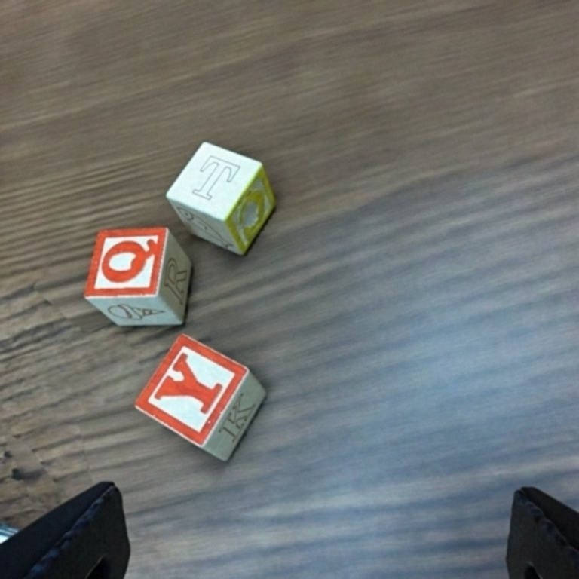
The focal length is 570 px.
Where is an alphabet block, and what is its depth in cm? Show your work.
Location: (151, 267)
Edge pixels: (88, 277), (189, 275)
Apparent size = √((189 - 88)² + (277 - 275)²) = 101 px
Real size ≈ 4.2 cm
Depth = focal length × real size / apparent size = 570 × 4.2 / 101 = 23.7 cm
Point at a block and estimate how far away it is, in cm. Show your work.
Location: (219, 192)
Edge pixels: (183, 170), (263, 222)
Apparent size = √((263 - 183)² + (222 - 170)²) = 95 px
Real size ≈ 4.1 cm
Depth = focal length × real size / apparent size = 570 × 4.1 / 95 = 24.6 cm
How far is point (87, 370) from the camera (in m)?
0.238
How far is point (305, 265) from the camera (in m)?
0.241
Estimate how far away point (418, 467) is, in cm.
19.8
